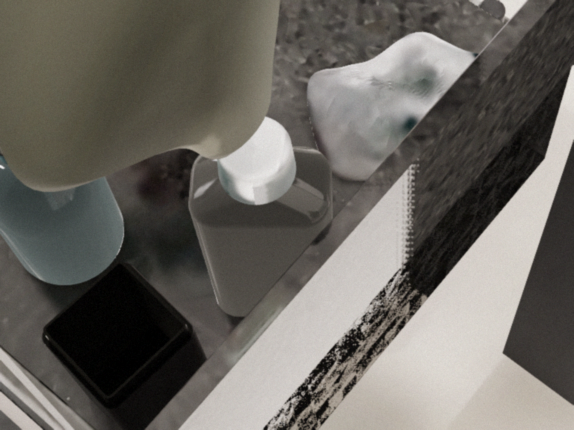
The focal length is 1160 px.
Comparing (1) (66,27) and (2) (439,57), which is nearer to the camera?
(1) (66,27)

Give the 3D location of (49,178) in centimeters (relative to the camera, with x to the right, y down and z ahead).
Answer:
(-8.2, -1.2, 39.9)

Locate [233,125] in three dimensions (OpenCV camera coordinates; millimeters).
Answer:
(-23, -38, 492)

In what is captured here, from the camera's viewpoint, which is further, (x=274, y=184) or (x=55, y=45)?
(x=274, y=184)

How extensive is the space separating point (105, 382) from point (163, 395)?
9.4cm

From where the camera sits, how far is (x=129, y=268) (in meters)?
0.676

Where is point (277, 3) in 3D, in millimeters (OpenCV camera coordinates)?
(-4, -83, 456)

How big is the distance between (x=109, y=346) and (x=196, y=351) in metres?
0.094

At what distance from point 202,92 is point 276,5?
0.151ft

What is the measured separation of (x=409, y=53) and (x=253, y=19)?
1.395 feet

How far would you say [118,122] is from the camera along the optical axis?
411mm

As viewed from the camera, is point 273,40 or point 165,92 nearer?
point 165,92

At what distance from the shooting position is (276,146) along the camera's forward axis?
604 millimetres

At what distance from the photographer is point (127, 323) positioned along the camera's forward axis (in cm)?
75.3

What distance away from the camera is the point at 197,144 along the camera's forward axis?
1.564 ft

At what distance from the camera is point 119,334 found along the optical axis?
0.754m

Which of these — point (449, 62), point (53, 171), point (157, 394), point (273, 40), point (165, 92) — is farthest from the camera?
point (449, 62)

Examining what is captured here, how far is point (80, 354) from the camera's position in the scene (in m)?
0.731

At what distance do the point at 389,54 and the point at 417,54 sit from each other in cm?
2.0

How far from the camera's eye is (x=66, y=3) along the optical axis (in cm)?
34.4

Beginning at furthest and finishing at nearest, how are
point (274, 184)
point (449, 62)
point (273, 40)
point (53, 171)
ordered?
point (449, 62)
point (274, 184)
point (273, 40)
point (53, 171)

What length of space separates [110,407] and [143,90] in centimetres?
28.8

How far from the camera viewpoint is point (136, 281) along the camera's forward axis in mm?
684
